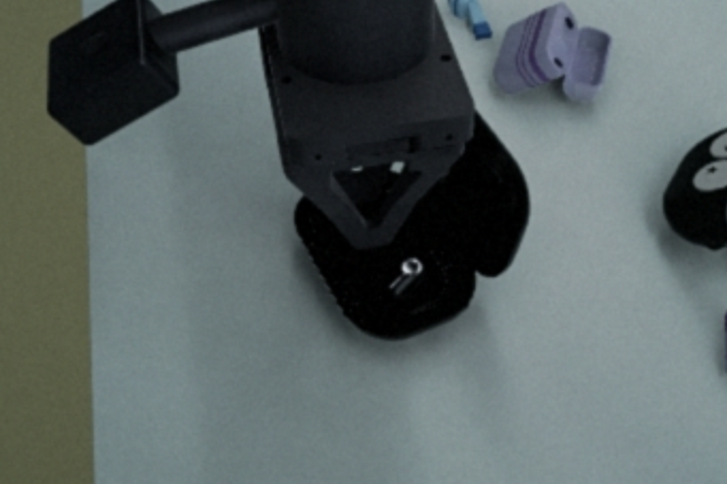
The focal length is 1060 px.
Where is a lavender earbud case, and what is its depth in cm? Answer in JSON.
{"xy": [521, 54], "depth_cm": 52.8}
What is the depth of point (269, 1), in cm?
36.0
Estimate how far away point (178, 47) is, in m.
0.365
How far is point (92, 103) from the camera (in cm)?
35.6
